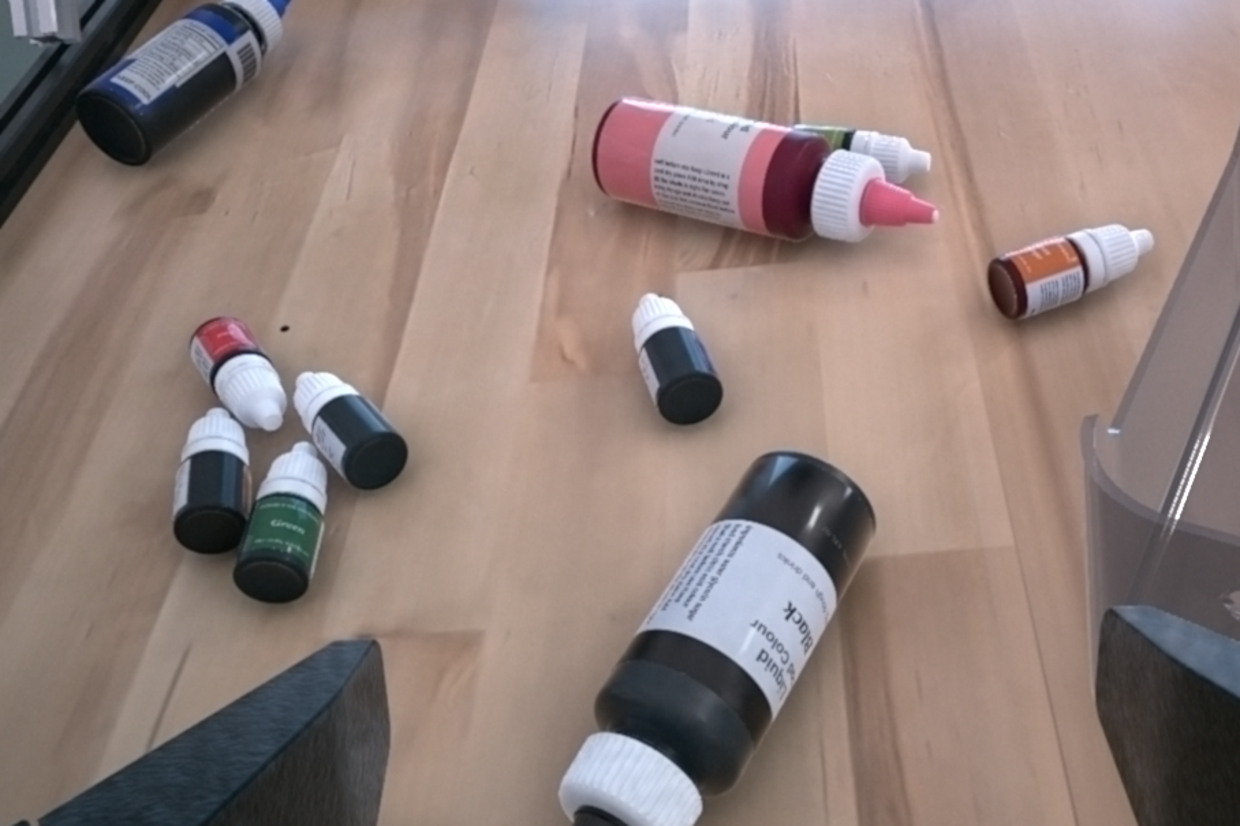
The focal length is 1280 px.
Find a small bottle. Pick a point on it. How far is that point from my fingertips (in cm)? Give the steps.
Where the fingertips would meet: at (744, 691), depth ≈ 10.8 cm
Small bottle: at (1045, 287), depth ≈ 36.6 cm
Forward = object depth - fingertip depth = 36.6 - 10.8 = 25.8 cm
Right of the fingertips ≈ 9.5 cm
Down from the fingertips ≈ -6.4 cm
Total distance = √(forward² + right² + down²) = √(25.8² + 9.5² + (-6.4)²) = 28.2 cm
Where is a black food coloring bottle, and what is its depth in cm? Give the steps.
Position in the image: (720, 661)
Opposite edges: (676, 573), (808, 656)
Size in pixels = √((808 - 676)² + (656 - 573)²) = 156 px
Physical size ≈ 3.4 cm
Depth = focal length × physical size / size in pixels = 1280 × 3.4 / 156 = 27.9 cm
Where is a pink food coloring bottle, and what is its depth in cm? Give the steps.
Position in the image: (652, 171)
Opposite edges: (696, 218), (720, 113)
Size in pixels = √((720 - 696)² + (218 - 113)²) = 108 px
Physical size ≈ 3.5 cm
Depth = focal length × physical size / size in pixels = 1280 × 3.5 / 108 = 41.5 cm
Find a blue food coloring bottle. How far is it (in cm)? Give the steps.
Position in the image: (155, 94)
Opposite edges: (92, 143), (254, 21)
Size in pixels = √((254 - 92)² + (143 - 21)²) = 203 px
Physical size ≈ 8.5 cm
Depth = focal length × physical size / size in pixels = 1280 × 8.5 / 203 = 53.6 cm
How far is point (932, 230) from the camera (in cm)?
41.7
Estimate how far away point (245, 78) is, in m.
0.546
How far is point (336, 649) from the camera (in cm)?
10.0
